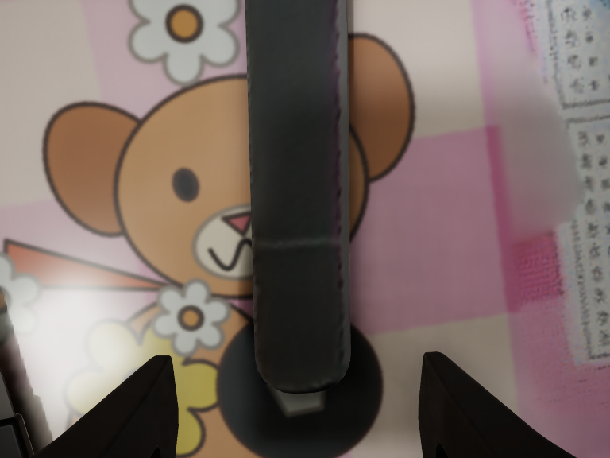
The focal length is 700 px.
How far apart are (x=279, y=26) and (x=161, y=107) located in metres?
0.03

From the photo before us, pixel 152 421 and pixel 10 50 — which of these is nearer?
pixel 152 421

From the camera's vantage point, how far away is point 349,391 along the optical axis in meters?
0.15

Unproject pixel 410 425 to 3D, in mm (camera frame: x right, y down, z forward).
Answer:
(23, 42, 151)

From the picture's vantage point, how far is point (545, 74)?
5.44 inches

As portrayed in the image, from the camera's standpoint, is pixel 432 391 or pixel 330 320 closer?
pixel 432 391

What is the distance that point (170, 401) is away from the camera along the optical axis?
0.11 m

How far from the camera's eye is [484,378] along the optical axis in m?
0.15

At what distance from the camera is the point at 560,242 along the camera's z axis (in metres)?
0.14

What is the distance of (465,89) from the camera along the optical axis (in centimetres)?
13.9

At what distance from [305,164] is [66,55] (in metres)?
0.05

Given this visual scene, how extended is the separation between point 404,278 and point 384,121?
0.03 metres

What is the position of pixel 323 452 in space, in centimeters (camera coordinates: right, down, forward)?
(0.4, 4.8, 15.1)

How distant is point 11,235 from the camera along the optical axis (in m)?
0.14

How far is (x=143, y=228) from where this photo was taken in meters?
0.14

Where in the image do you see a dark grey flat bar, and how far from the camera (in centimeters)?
[315, 230], 13.9 centimeters

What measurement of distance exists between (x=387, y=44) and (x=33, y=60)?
0.228ft
